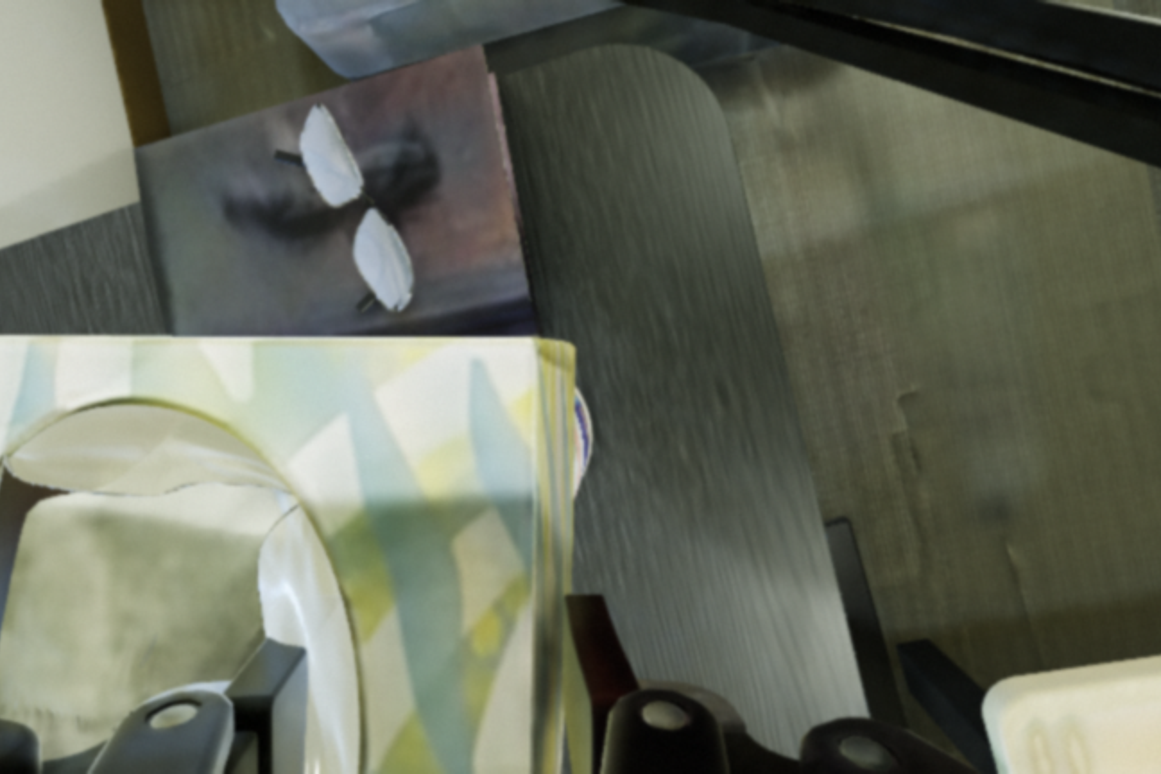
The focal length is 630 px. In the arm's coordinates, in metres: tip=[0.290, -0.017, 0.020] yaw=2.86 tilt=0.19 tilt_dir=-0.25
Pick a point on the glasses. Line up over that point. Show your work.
Glasses: pixel (382, 244)
Where the gripper would land: (511, 547)
Error right in the image ≈ -0.107 m
Error up in the image ≈ 0.115 m
Image right, in the arm's axes = (cos(yaw), sin(yaw)) = (cos(2.86), sin(2.86)) = (-0.961, 0.278)
Image up, in the arm's axes = (-sin(yaw), cos(yaw)) = (-0.278, -0.961)
Move = error right · image right + error up · image up = -0.107 · (-0.961, 0.278) + 0.115 · (-0.278, -0.961) = (0.071, -0.140) m
Target = tip + move = (0.290, -0.017) + (0.071, -0.140) = (0.361, -0.157) m
Distance to move = √(0.071² + (-0.140)²) = 0.157 m
Lined up to begin with (within 0.02 m)? 0.157 ≥ 0.02, so no
